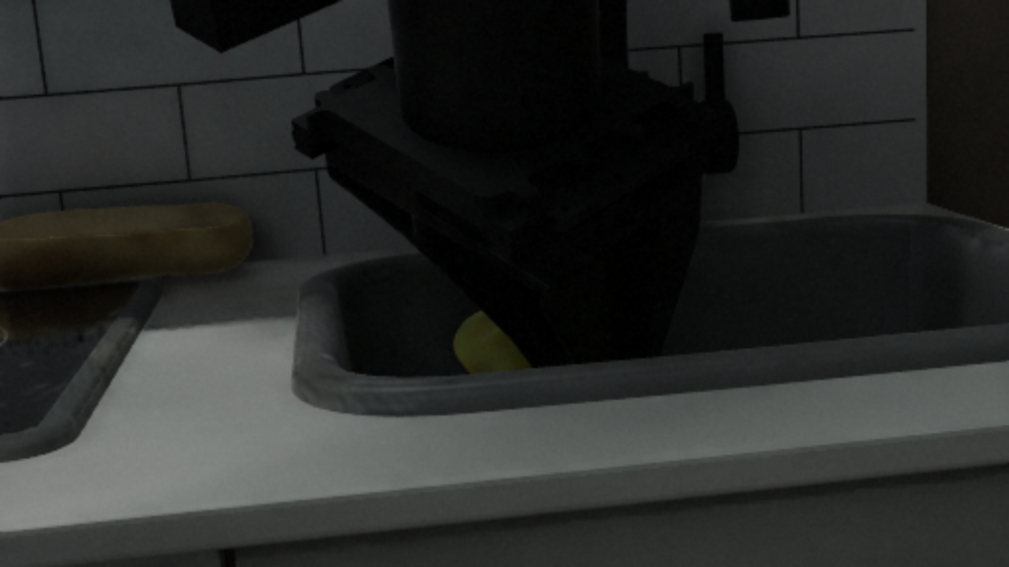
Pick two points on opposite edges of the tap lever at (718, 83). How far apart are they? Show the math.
Real span ≈ 5.4 cm
Edge pixels: (715, 31), (723, 172)
Apparent span = √((723 - 715)² + (172 - 31)²) = 141 px
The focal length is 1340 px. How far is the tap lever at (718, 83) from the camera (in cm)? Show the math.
Depth = focal length × real span / apparent span = 1340 × 5.4 / 141 = 51.3 cm
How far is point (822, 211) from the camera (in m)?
0.562
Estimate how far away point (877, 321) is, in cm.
50.3
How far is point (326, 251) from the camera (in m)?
0.540
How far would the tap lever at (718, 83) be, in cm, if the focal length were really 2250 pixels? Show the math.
Depth = focal length × real span / apparent span = 2250 × 5.4 / 141 = 86.2 cm
